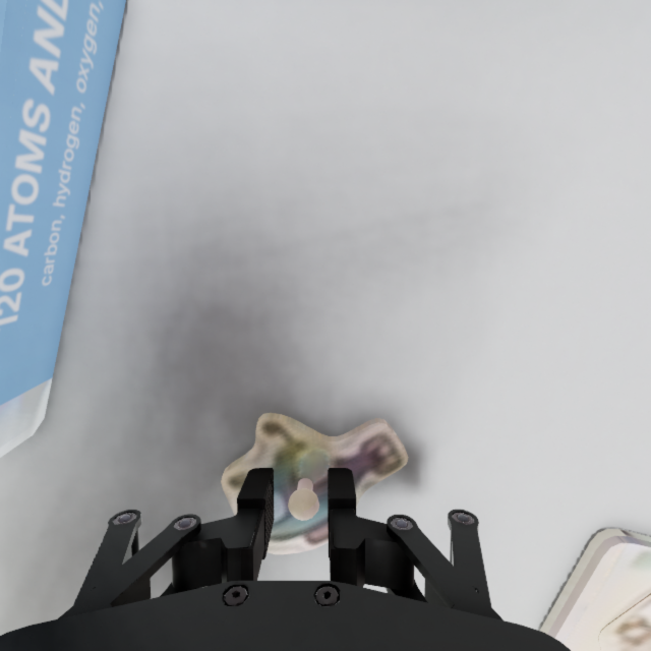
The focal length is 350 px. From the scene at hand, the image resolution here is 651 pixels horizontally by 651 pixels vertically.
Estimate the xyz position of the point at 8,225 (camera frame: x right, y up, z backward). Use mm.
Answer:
(-70, 22, -76)

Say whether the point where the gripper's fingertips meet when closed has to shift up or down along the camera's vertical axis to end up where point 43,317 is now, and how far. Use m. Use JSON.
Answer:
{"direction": "up", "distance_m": 0.058}

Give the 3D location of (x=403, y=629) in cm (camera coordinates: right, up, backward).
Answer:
(1.2, -4.8, -5.4)

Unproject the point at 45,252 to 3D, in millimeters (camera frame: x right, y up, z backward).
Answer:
(-73, 19, -90)

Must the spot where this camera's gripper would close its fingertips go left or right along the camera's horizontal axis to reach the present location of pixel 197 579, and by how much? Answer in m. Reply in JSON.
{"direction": "left", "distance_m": 0.023}

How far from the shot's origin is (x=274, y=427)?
0.113 m

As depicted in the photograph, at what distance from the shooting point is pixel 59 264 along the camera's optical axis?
0.317 ft

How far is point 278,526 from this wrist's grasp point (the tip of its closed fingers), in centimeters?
1.9

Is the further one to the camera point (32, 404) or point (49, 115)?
point (32, 404)

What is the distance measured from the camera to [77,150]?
89 mm

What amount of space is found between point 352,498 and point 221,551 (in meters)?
0.036

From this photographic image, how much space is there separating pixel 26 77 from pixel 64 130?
0.046ft

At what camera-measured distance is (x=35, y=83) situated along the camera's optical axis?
71 millimetres

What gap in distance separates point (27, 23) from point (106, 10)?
25 millimetres

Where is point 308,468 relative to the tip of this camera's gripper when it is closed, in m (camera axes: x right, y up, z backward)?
(0.002, 0.008, -0.003)

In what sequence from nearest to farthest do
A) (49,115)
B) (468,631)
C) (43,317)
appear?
(468,631), (49,115), (43,317)

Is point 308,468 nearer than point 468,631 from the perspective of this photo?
No

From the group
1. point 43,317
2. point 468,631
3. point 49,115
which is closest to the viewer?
point 468,631

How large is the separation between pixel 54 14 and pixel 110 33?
0.73 inches

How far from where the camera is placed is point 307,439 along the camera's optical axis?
0.114m

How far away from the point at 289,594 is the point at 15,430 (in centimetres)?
9.7

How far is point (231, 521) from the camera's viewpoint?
0.091 m

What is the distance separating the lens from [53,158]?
0.269 ft

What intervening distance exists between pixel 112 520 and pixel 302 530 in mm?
62

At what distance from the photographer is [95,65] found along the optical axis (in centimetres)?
8.5

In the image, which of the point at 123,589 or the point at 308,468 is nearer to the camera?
the point at 123,589

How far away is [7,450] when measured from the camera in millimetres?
105
